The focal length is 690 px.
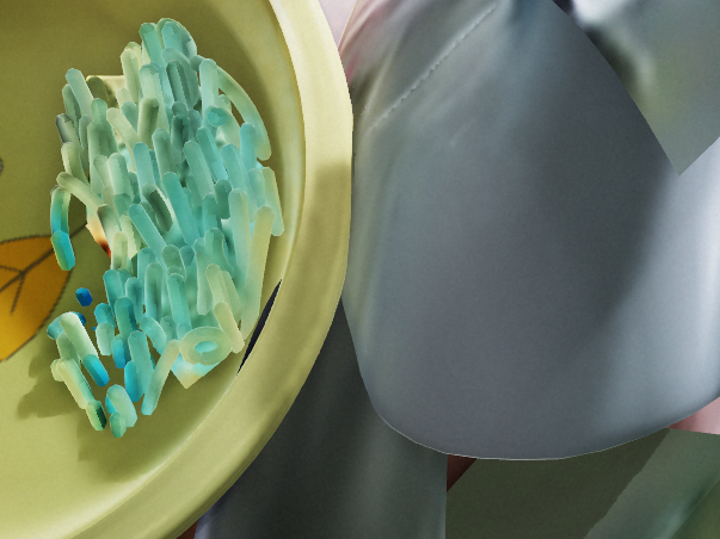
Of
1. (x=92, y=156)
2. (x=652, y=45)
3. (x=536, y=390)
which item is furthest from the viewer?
(x=92, y=156)

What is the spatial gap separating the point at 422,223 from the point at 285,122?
0.220 feet

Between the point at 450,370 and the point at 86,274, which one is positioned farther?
the point at 86,274

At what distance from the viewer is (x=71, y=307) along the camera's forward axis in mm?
233

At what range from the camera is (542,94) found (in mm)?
165

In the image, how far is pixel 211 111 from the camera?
20.9 centimetres

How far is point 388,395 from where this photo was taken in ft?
0.558

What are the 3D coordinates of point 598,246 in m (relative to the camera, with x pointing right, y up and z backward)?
(0.056, 0.005, -0.163)

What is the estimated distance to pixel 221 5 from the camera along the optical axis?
8.69 inches

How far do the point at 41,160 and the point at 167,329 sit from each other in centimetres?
7.5

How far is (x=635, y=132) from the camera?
162mm

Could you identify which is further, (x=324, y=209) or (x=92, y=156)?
(x=92, y=156)

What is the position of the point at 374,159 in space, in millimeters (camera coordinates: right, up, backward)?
(4, 28, -172)

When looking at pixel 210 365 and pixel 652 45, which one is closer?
pixel 652 45

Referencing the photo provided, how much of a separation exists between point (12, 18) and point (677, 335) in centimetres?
24.0

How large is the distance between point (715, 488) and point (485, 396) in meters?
0.051

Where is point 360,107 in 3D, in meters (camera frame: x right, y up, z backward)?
(0.000, 0.043, -0.184)

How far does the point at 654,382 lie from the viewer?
0.163 metres

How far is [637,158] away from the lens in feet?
0.530

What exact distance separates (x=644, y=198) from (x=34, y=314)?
7.56 inches

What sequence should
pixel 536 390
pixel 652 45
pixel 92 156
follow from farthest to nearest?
pixel 92 156 > pixel 536 390 > pixel 652 45

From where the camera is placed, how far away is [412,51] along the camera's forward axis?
0.582 ft

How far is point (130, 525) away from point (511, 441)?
0.090m
